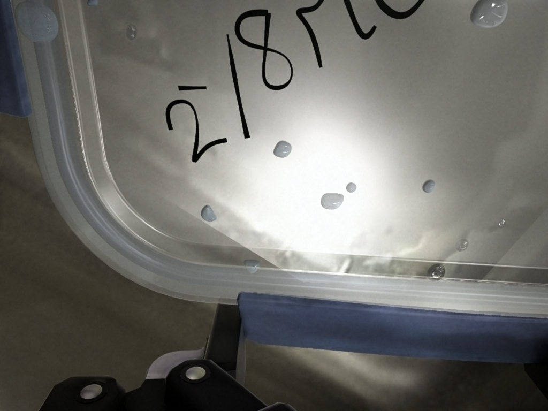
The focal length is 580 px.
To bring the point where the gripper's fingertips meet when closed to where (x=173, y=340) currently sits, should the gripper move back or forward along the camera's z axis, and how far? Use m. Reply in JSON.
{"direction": "forward", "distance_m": 0.061}

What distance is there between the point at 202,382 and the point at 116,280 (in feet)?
0.437

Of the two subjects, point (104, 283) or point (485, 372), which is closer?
point (104, 283)

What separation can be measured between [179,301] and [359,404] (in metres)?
0.094

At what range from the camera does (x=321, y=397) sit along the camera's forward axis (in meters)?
0.252

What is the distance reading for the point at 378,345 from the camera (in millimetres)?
145

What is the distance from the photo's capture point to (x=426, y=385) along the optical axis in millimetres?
267

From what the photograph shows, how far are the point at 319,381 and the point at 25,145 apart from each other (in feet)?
0.519

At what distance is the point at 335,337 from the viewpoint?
14.3cm

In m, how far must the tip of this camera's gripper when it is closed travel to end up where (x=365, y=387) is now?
0.110

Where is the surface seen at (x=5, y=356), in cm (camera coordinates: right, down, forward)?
(-7.9, 4.5, 17.2)

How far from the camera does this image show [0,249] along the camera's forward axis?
0.212 metres

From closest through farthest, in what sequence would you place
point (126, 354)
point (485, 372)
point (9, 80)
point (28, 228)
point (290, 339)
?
point (9, 80) → point (290, 339) → point (126, 354) → point (28, 228) → point (485, 372)

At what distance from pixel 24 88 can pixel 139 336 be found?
126 mm

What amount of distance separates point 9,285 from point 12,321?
0.060ft

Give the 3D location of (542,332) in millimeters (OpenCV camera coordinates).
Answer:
(62, 29, 134)

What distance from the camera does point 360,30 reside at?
111 mm

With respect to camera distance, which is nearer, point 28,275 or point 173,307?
point 28,275

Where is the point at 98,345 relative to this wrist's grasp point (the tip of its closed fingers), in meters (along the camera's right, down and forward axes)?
(-0.091, 0.017, 0.033)

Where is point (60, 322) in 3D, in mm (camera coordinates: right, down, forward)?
(-73, 40, 199)

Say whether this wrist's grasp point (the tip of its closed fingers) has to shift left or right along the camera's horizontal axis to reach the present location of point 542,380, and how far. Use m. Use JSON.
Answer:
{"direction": "right", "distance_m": 0.038}

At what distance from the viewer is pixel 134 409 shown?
0.109 metres

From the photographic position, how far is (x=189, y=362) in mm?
114

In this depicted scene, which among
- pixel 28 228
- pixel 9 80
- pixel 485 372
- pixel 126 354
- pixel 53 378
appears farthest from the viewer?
pixel 485 372

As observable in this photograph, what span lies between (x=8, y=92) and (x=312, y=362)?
0.183 m

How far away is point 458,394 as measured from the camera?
0.863 ft

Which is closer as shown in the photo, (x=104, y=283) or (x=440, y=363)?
(x=104, y=283)
